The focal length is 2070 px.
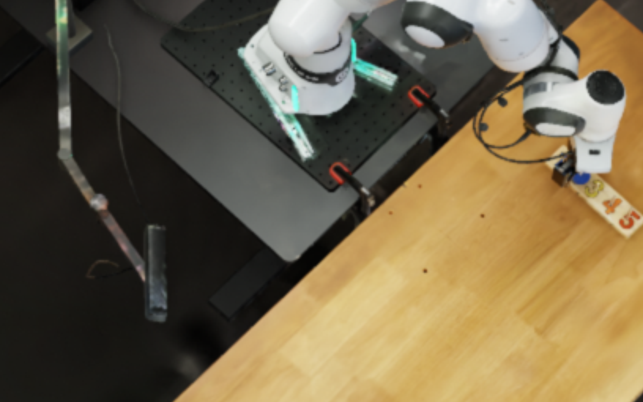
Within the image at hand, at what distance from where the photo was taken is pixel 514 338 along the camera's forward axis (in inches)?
150.37

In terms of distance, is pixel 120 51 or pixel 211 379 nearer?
pixel 211 379

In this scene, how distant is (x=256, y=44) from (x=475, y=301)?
650mm

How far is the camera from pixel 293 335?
3810mm

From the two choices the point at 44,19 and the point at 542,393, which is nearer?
the point at 542,393

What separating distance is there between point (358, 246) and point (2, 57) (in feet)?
4.143

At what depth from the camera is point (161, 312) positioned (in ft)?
11.274

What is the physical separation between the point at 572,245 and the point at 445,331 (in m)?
0.303

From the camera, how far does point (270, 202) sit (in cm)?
391.5

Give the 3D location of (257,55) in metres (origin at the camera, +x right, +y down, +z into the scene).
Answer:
(-0.122, -0.277, 3.958)

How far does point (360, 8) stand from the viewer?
3.501 m

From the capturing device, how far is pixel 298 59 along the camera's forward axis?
3793 mm

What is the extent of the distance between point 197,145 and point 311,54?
1.145 ft

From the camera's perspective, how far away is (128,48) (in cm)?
404.1

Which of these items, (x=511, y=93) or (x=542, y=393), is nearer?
(x=542, y=393)

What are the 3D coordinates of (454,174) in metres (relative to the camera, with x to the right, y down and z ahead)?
(0.254, -0.051, 3.953)

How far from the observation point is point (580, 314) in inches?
151.27
